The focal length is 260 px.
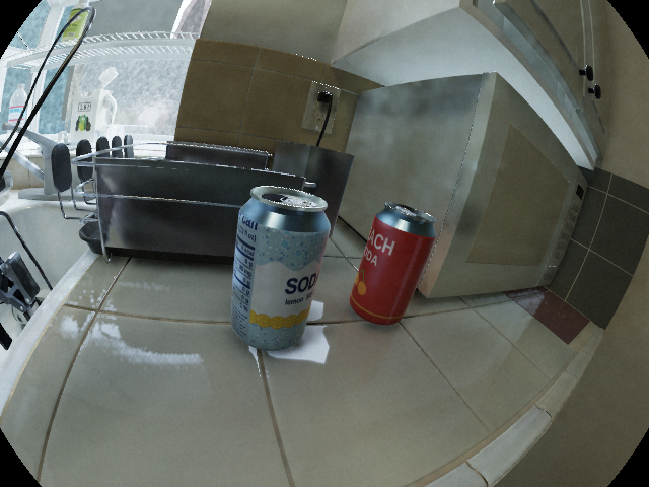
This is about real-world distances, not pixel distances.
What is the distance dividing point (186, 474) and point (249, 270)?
0.136 m

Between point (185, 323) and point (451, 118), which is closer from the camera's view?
point (185, 323)

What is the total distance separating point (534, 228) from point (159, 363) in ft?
1.785

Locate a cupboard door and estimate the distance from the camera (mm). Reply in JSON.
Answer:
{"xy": [589, 125], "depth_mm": 262}

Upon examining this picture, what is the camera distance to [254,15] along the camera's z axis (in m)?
0.391

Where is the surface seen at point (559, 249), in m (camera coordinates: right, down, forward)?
(0.568, 0.013, 0.439)

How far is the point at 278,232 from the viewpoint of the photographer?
0.493 feet

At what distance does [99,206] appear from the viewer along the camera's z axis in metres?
0.195

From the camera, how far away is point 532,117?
0.247 meters

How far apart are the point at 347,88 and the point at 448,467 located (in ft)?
2.176

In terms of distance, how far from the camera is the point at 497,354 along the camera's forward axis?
24.1 cm

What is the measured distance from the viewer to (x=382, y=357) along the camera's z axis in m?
0.217

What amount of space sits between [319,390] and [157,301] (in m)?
0.169

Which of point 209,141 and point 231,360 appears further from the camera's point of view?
point 209,141

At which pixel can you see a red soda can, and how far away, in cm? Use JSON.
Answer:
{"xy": [389, 234], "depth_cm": 22.6}

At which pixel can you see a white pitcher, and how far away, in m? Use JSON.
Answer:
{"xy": [93, 115], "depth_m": 0.502}

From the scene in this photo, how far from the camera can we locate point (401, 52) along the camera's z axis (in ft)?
1.062

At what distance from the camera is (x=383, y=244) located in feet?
0.761

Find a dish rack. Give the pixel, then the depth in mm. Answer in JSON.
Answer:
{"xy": [145, 199], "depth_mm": 213}

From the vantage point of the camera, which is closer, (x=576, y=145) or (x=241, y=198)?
(x=241, y=198)

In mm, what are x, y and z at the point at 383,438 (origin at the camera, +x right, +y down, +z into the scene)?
(40, 133, 137)
